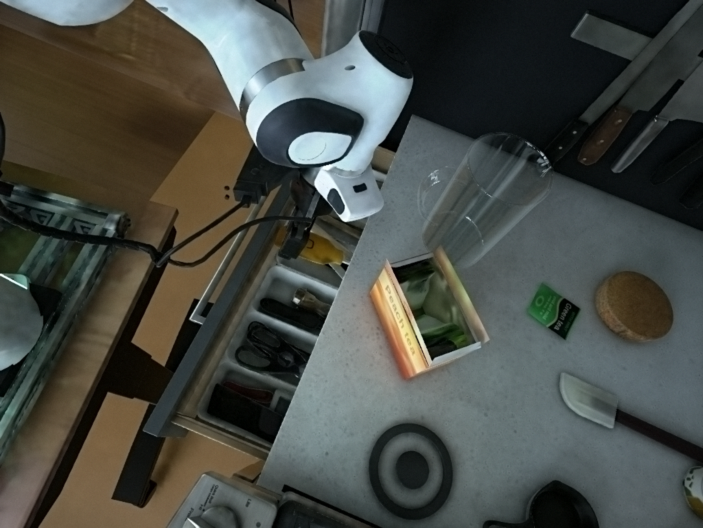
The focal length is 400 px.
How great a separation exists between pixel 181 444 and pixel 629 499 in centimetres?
121.2

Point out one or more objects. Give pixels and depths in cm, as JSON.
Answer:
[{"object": "glass jug", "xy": [460, 223], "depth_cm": 54.6}, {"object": "kitchen knife", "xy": [683, 16], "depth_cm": 48.7}]

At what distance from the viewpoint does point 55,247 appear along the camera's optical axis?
702 mm

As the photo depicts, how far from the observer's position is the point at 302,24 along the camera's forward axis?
2167mm

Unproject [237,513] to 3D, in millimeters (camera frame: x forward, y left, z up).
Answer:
(457, 131, -286)

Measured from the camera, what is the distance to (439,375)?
0.58m

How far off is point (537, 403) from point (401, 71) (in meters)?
0.49

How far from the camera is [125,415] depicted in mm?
1291

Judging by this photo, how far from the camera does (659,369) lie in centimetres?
63.2

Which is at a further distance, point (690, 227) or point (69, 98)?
point (69, 98)

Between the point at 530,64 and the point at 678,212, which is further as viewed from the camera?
the point at 678,212

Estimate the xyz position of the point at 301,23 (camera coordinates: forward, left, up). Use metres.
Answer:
(2.167, 0.275, 1.306)

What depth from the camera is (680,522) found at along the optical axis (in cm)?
54.3

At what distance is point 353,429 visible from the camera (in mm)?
532

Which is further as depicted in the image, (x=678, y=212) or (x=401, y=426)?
(x=678, y=212)

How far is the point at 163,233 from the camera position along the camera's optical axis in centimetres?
78.5

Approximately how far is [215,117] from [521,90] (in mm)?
1528

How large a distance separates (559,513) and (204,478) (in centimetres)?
45.8
